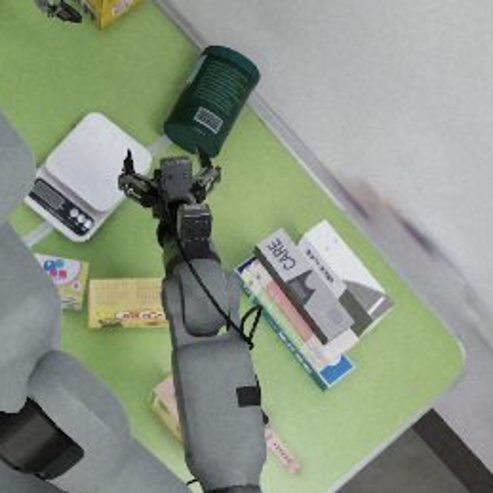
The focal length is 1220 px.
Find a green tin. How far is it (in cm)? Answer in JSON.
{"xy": [221, 103], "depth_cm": 194.8}
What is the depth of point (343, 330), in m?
1.764
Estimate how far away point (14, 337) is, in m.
1.292
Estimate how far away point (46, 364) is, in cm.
128.9
